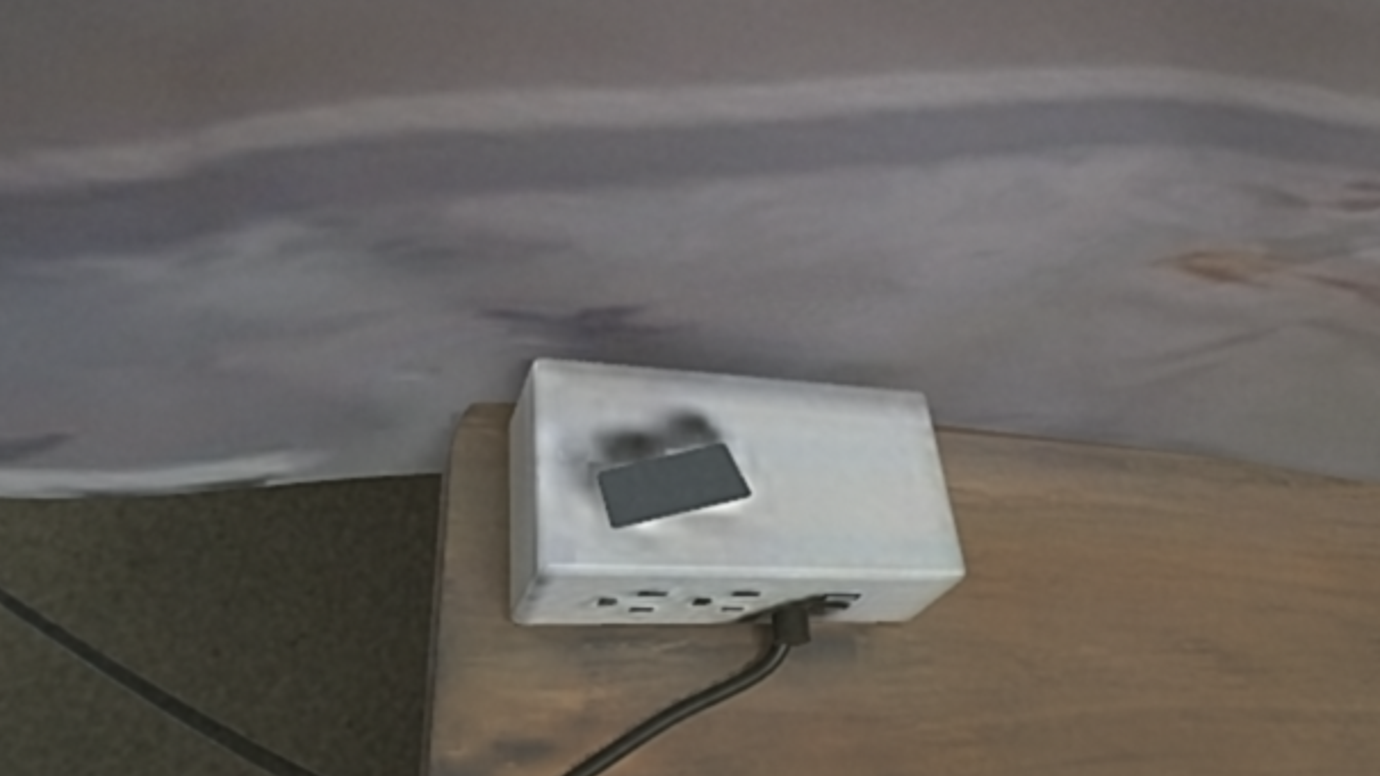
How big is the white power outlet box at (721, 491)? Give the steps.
True size ~ 14.2 cm
Edge pixels: (510, 491), (947, 491)
Size in pixels = 947 - 510 = 437 px
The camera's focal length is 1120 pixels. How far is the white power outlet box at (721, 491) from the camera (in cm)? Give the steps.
Distance = focal length * true size / size in pixels = 1120 * 14.2 / 437 = 36.4 cm
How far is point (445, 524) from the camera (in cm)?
35.5
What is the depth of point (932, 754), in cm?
37.9
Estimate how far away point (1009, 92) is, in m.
0.288
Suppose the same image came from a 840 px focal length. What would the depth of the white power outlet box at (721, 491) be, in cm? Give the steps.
Distance = focal length * true size / size in pixels = 840 * 14.2 / 437 = 27.3 cm
